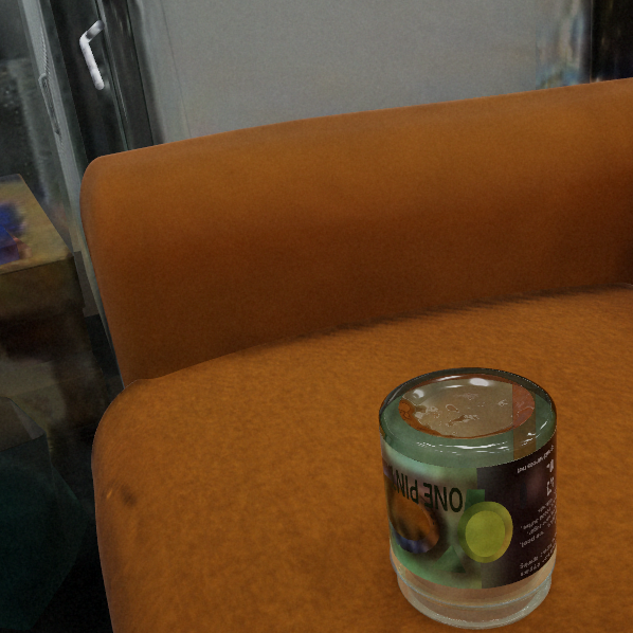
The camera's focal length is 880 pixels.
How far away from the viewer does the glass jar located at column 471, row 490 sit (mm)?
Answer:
392
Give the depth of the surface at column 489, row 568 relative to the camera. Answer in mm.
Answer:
409
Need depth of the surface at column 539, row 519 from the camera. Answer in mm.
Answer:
410
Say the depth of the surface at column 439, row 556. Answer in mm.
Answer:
412
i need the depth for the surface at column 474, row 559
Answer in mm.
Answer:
406
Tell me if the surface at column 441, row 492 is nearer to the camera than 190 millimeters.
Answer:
nope
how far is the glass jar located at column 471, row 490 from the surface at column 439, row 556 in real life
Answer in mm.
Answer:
42
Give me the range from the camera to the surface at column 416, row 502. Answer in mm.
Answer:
407
